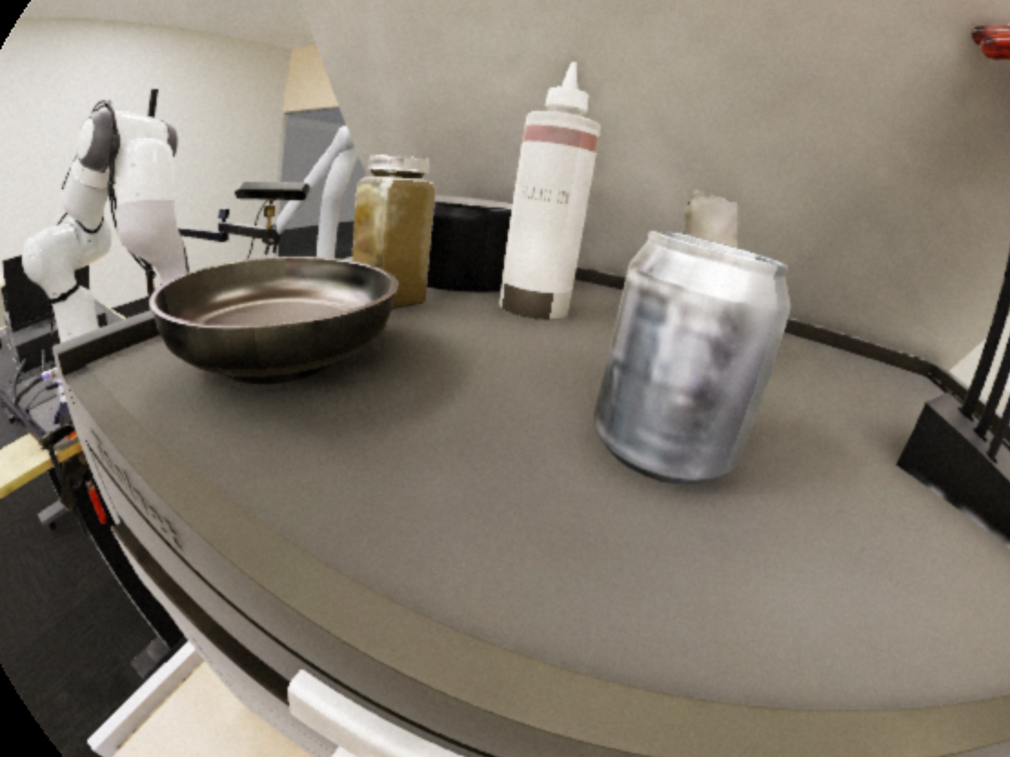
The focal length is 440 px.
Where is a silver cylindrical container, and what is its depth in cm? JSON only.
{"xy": [705, 415], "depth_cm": 14.1}
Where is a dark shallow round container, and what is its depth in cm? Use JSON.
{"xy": [286, 326], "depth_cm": 14.1}
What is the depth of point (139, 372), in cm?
15.2
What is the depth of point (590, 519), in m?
0.135
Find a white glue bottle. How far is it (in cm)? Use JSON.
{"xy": [555, 197], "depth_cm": 28.8}
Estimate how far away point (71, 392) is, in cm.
12.3
